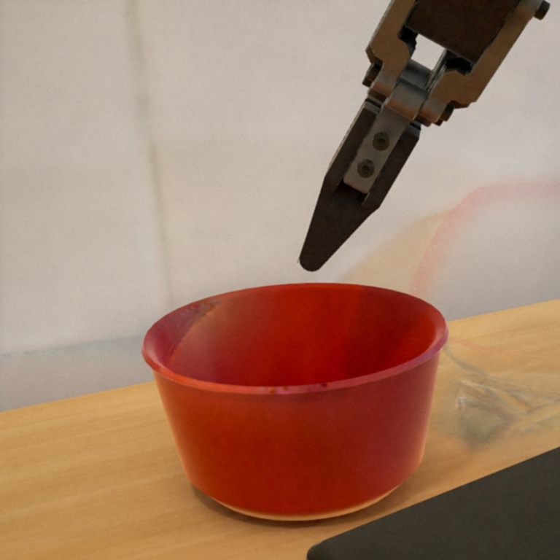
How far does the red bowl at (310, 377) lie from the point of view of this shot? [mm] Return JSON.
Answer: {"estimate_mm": 486}
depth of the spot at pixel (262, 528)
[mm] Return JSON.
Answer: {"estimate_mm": 418}
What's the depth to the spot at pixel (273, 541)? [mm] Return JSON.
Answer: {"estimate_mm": 410}
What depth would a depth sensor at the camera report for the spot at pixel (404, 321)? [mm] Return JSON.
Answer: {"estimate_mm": 462}
